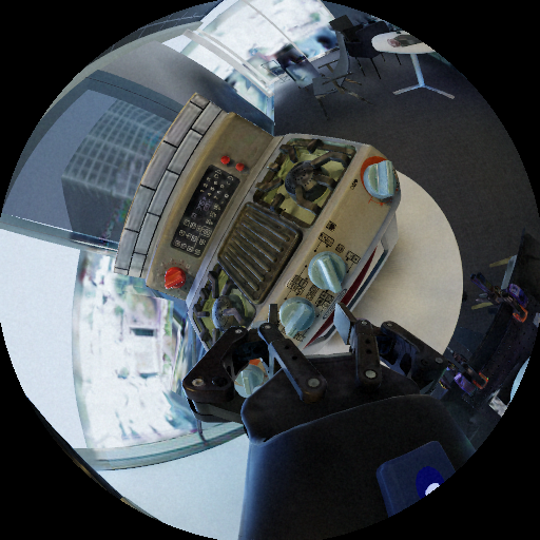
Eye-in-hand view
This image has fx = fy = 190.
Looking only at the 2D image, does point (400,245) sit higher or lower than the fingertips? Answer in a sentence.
Point (400,245) is higher in the 2D image.
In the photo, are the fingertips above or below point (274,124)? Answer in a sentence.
In the photo, the fingertips are below point (274,124).
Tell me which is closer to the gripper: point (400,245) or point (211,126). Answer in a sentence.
I'd say point (211,126).
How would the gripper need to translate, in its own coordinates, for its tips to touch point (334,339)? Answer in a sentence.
I'd say 15.0 centimetres to the right, 23.9 centimetres down and 29.5 centimetres forward.
